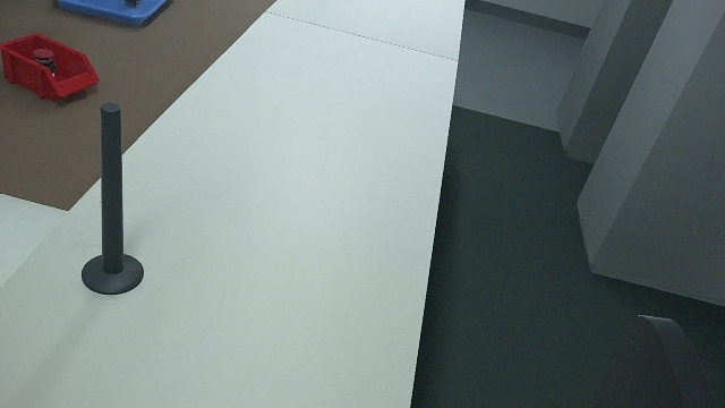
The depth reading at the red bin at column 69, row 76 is 1.49 metres.
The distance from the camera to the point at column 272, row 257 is 1.15 metres.
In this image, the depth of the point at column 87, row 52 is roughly 1.62 metres.
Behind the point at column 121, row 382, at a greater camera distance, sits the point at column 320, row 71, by 0.90 metres.
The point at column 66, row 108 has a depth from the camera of 1.40 metres.
